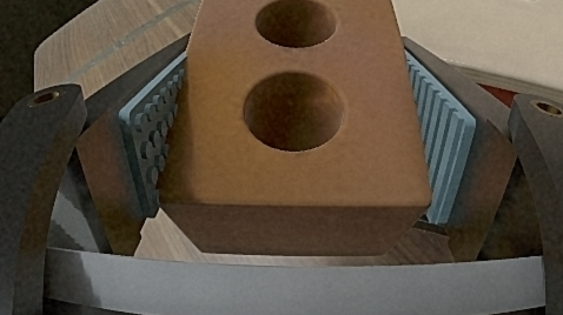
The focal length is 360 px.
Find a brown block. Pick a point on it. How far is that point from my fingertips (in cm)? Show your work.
Where the fingertips would meet: at (298, 67), depth ~ 10.9 cm
Brown block: at (310, 139), depth ~ 10.2 cm
Forward = object depth - fingertip depth = 10.2 - 10.9 = -0.7 cm
Right of the fingertips ~ 0.4 cm
Down from the fingertips ~ 2.3 cm
Distance = sqrt(forward**2 + right**2 + down**2) = sqrt((-0.7)**2 + 0.4**2 + 2.3**2) = 2.4 cm
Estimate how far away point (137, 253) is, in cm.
25.0
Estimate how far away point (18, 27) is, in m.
1.28
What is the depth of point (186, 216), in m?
0.07
